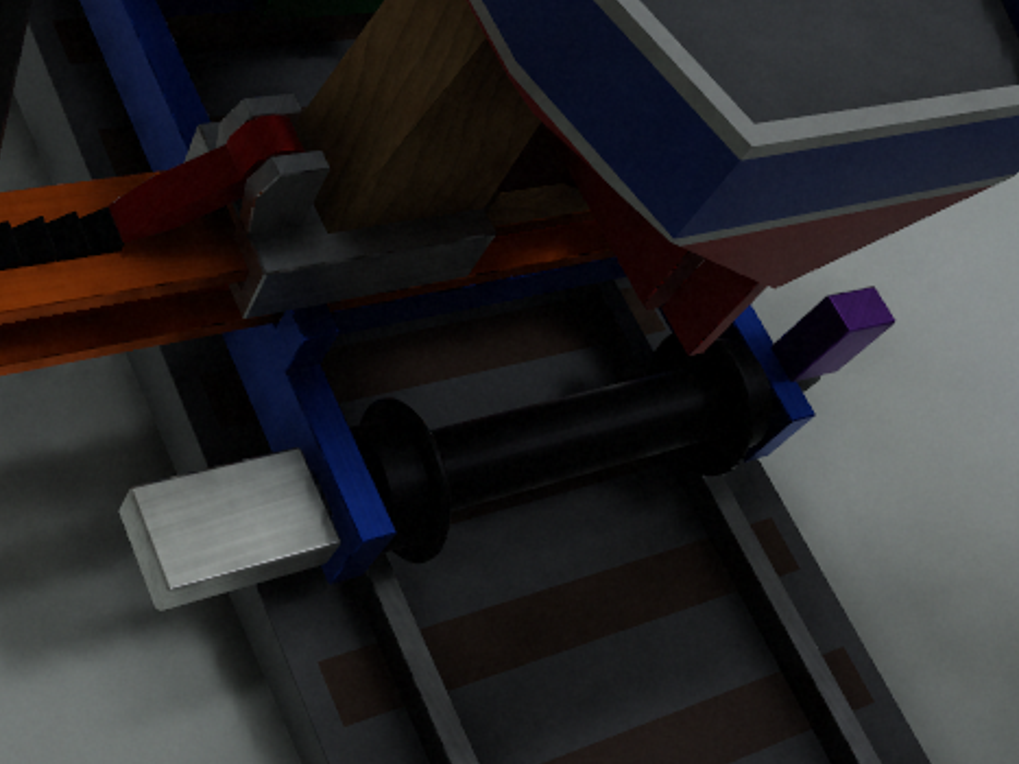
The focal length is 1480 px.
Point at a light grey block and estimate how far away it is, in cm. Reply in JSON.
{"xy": [169, 518], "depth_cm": 27.0}
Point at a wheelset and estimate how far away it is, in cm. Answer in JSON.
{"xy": [555, 442], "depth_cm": 30.6}
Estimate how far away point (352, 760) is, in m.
0.286
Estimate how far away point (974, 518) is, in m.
0.396
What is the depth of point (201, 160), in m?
0.256
